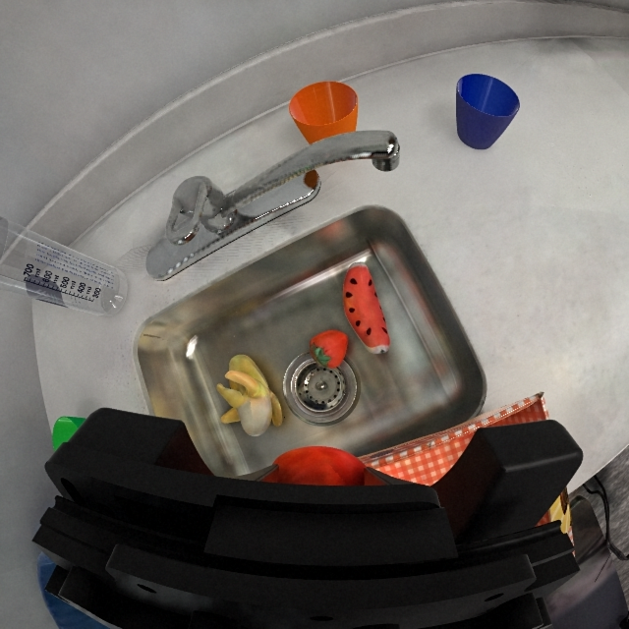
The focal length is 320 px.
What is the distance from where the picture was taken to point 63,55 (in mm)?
187

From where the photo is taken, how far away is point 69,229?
413mm

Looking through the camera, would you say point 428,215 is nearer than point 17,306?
Yes

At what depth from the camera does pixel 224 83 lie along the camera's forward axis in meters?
0.327

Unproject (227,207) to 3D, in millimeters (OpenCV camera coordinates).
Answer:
(-92, -113, 317)

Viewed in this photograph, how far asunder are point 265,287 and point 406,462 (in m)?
0.317

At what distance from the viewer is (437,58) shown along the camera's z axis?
372mm

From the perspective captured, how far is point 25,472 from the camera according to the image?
501 mm

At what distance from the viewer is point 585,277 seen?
0.923 ft

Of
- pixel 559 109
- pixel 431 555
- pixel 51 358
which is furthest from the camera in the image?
pixel 51 358

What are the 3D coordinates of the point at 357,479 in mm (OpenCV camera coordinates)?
(20, 78, 137)

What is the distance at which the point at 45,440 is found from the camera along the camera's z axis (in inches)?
22.45

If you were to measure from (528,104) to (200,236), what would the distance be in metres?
0.510

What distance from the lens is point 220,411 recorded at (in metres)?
0.490

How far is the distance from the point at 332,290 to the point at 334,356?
0.108 metres

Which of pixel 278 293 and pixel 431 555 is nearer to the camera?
pixel 431 555

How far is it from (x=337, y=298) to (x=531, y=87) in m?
0.481
